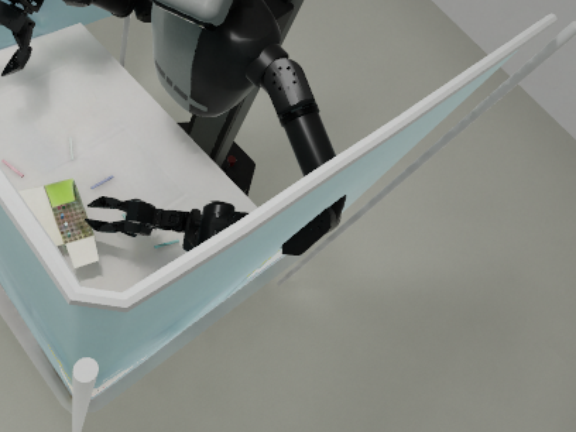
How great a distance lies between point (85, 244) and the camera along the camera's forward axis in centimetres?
140.5

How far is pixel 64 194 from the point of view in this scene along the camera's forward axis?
1431mm

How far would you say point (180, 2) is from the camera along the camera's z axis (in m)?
1.030

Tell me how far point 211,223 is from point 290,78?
1.239 ft

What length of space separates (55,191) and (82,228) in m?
0.118

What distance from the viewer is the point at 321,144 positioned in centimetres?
117.9

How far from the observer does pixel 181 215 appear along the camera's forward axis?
127.5 cm

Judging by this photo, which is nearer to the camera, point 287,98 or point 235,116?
point 287,98

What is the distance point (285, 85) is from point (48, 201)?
2.343 feet

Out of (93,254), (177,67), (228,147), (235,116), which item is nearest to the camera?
(177,67)

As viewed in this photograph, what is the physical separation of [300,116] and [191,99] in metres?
0.321

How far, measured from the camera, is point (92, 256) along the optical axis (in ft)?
4.575

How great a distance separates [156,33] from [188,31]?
13.7 cm

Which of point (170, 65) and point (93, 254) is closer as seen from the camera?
point (170, 65)

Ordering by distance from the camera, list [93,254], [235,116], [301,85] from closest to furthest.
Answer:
[301,85] → [93,254] → [235,116]

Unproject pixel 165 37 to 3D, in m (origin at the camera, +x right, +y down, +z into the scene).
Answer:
(-0.278, -0.406, 1.232)

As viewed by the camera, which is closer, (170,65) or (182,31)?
(182,31)

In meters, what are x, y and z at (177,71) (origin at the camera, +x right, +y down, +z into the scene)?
(-0.263, -0.344, 1.290)

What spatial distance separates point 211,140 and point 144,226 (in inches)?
24.78

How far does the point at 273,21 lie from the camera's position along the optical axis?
1195 millimetres

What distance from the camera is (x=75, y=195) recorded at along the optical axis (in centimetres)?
143.7

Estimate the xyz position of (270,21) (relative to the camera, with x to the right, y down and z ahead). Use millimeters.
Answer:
(-39, -427, 1189)

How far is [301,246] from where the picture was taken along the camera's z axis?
117.1 centimetres
